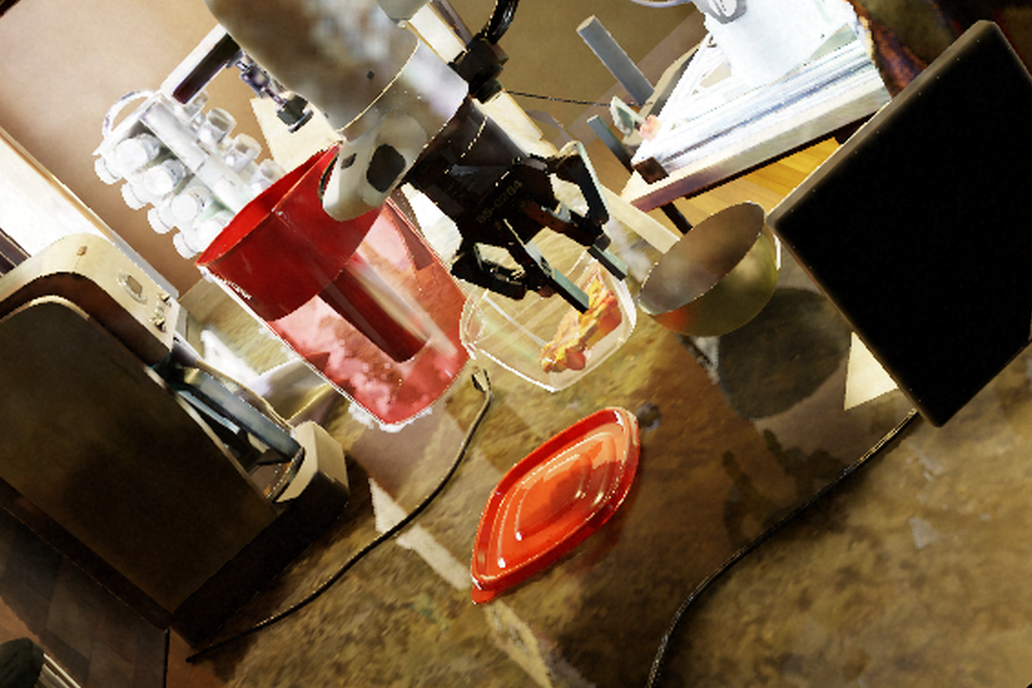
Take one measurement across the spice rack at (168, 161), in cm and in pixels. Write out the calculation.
True size ~ 23.1 cm
Opposite edges: (131, 208), (227, 111)
Size in the image = sqrt((227 - 131)**2 + (208 - 111)**2) = 136 px
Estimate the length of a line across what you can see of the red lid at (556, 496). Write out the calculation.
True size ~ 16.2 cm
Opposite edges: (472, 560), (638, 436)
Size in the image = sqrt((638 - 472)**2 + (560 - 436)**2) = 207 px
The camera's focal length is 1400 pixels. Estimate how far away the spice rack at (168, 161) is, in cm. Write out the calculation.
Distance = focal length * true size / size in the image = 1400 * 23.1 / 136 = 237.8 cm
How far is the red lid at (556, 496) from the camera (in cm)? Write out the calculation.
Distance = focal length * true size / size in the image = 1400 * 16.2 / 207 = 109.6 cm
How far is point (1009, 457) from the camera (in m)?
0.763
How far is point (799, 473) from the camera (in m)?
0.887
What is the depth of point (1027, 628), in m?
0.663
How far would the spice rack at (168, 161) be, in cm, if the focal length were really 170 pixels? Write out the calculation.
Distance = focal length * true size / size in the image = 170 * 23.1 / 136 = 28.9 cm
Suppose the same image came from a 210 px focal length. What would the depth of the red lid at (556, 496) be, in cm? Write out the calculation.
Distance = focal length * true size / size in the image = 210 * 16.2 / 207 = 16.4 cm
